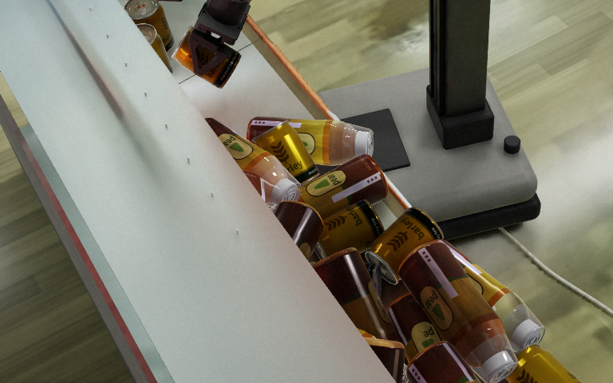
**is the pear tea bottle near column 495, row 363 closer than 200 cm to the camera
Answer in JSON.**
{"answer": true}

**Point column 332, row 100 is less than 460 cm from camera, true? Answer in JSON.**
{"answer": true}

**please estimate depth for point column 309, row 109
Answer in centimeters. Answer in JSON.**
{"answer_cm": 163}

